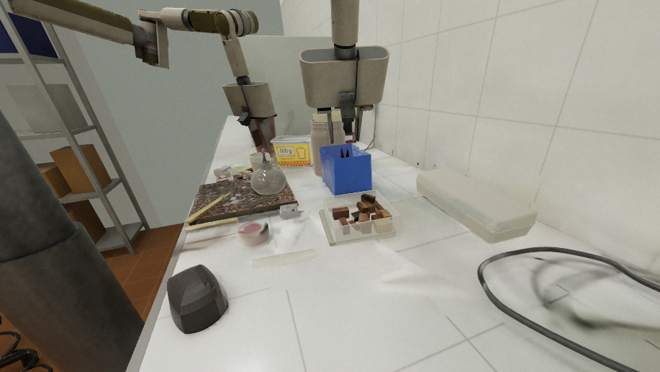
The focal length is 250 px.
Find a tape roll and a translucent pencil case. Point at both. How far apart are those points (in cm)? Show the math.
Tape roll: pixel (255, 233), depth ≈ 40.9 cm
Translucent pencil case: pixel (452, 187), depth ≈ 49.6 cm
Difference in the image plane ≈ 36.2 cm
Depth difference = 49.6 - 40.9 = 8.7 cm
Total distance = sqrt(difference in the image plane^2 + depth difference^2) = sqrt(36.2^2 + 8.7^2) = 37.2 cm
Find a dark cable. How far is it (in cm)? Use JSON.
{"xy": [610, 363], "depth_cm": 19.9}
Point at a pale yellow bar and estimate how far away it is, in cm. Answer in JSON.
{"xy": [205, 226], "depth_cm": 46.7}
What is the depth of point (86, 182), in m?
1.802
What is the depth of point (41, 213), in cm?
43.5
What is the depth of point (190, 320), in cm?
26.9
